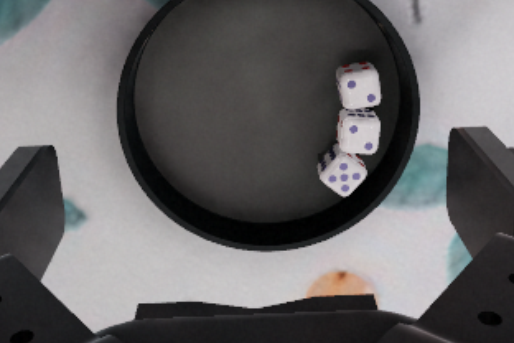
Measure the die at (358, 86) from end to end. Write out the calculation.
Real span ~ 1.3 cm
Edge pixels: (355, 62), (361, 107)
Span in pixels = sqrt((361 - 355)**2 + (107 - 62)**2) = 45 px
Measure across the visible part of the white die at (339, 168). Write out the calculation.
Real span ~ 1.3 cm
Edge pixels: (324, 156), (358, 184)
Span in pixels = sqrt((358 - 324)**2 + (184 - 156)**2) = 44 px
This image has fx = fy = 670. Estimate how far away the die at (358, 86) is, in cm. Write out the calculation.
Depth = focal length * real span / span in pixels = 670 * 1.3 / 45 = 19.4 cm
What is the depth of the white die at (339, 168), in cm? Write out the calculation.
Depth = focal length * real span / span in pixels = 670 * 1.3 / 44 = 19.8 cm
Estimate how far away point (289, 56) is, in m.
0.19
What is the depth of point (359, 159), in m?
0.20
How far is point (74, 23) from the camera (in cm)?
19.3
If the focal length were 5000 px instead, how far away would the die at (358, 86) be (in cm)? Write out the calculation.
Depth = focal length * real span / span in pixels = 5000 * 1.3 / 45 = 144.4 cm
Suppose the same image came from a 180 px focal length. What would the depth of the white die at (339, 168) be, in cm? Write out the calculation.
Depth = focal length * real span / span in pixels = 180 * 1.3 / 44 = 5.3 cm
